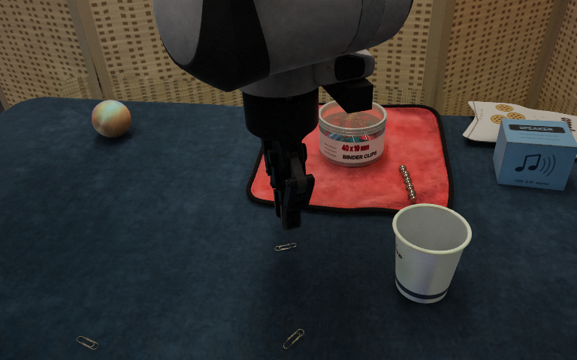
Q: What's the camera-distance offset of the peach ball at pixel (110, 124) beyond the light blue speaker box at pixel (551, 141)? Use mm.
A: 160 millimetres.
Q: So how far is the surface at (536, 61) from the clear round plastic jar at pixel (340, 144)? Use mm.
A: 1228 millimetres.
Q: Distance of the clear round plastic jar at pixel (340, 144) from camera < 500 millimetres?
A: No.
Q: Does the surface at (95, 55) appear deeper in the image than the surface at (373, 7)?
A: Yes.
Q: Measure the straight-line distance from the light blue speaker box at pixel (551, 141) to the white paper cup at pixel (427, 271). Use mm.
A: 306 millimetres.
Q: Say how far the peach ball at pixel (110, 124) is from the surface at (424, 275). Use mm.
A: 573 millimetres.
